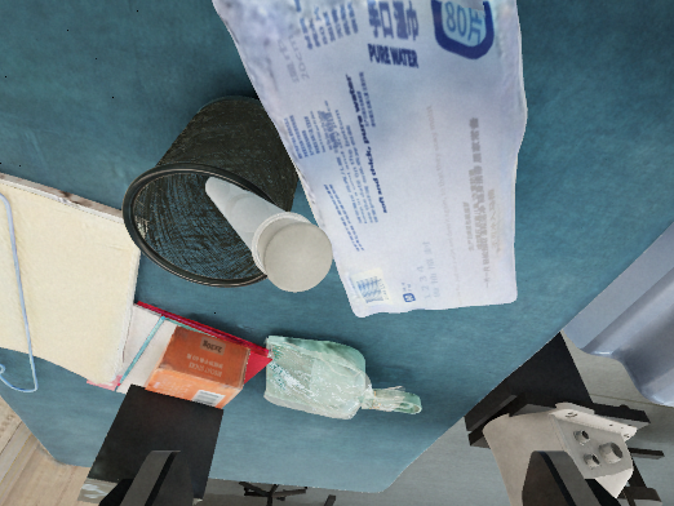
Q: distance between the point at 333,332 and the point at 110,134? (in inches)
12 in

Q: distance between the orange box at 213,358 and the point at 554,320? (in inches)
15 in

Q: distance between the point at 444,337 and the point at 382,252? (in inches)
11 in

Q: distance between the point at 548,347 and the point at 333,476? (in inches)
21 in

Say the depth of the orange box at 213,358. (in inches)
16 in

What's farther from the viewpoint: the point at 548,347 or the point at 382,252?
the point at 548,347

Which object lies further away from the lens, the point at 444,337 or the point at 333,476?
the point at 333,476

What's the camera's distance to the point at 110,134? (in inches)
11 in

